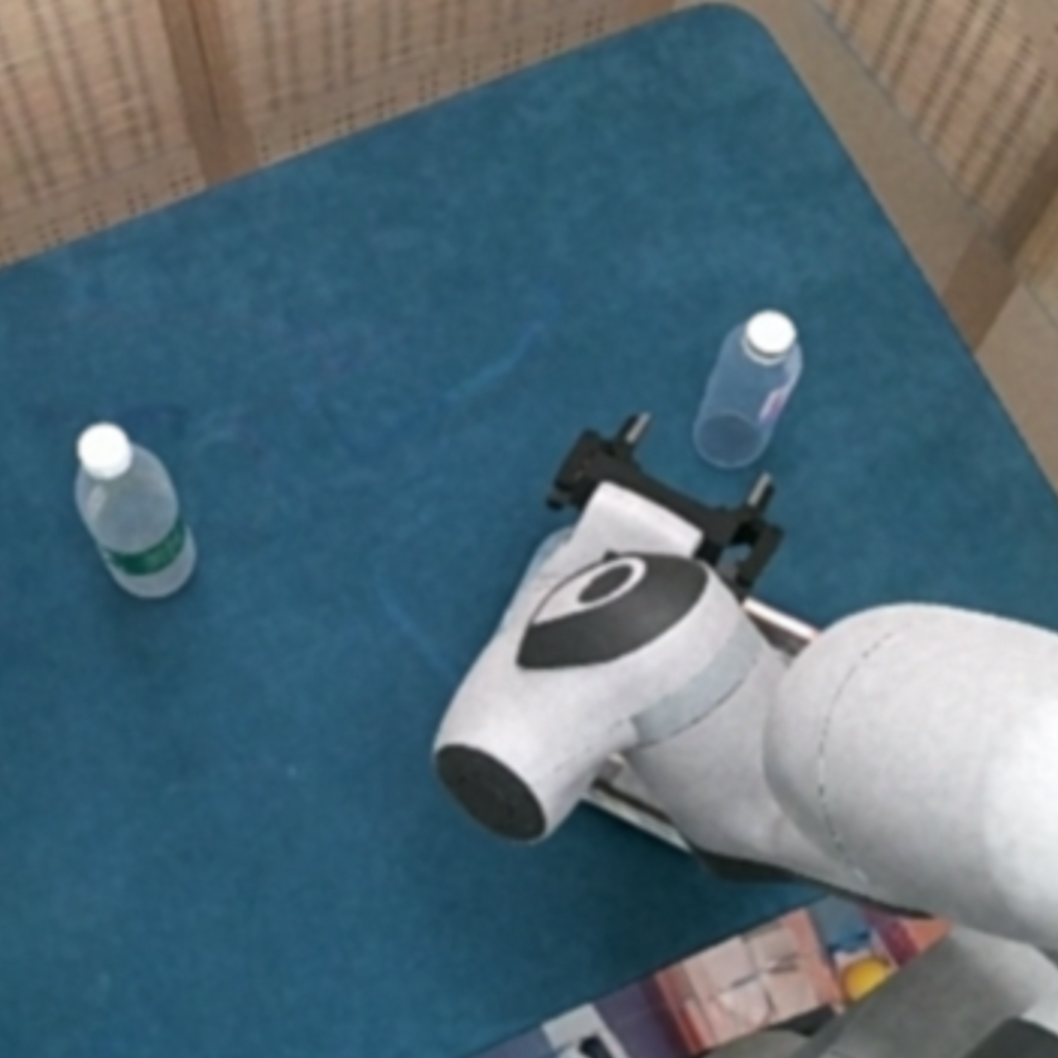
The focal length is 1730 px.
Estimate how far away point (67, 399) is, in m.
1.36
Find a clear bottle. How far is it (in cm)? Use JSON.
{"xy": [727, 441], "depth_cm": 126.6}
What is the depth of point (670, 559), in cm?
87.3
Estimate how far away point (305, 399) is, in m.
1.35
